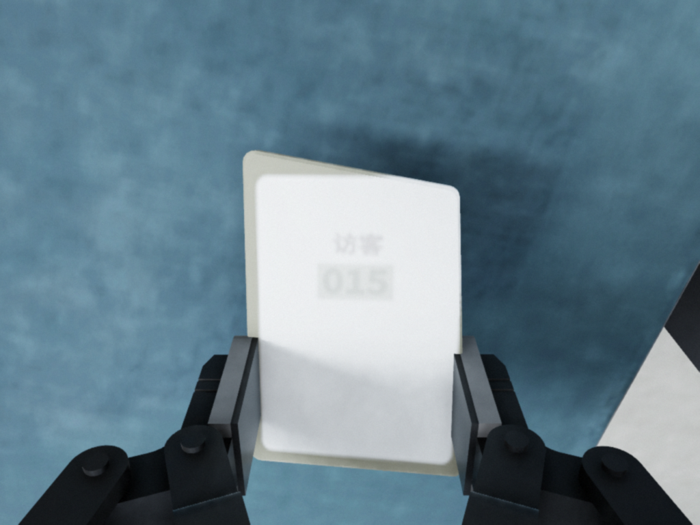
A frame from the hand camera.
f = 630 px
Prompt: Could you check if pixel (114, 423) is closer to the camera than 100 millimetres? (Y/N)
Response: N.

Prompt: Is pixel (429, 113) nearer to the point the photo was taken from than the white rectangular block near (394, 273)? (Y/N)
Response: N.

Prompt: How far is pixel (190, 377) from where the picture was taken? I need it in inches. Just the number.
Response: 9.3

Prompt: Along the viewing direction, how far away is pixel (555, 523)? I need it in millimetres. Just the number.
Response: 128

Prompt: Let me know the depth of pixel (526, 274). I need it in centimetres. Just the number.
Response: 21.7

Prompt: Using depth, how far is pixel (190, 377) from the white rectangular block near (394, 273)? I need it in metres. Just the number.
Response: 0.114

